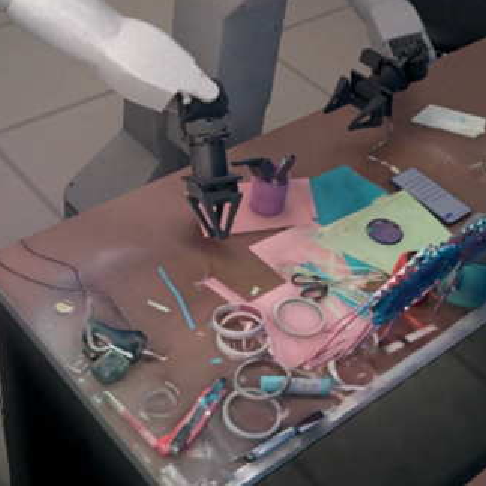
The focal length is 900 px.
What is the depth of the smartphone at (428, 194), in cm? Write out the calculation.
Real size ≈ 16.4 cm
Edges: (399, 172), (461, 219)
Apparent size = √((461 − 399)² + (219 − 172)²) = 78 px
Depth = focal length × real size / apparent size = 900 × 16.4 / 78 = 189.2 cm
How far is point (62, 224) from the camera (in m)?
1.657
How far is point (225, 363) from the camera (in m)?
1.449
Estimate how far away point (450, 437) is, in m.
2.282
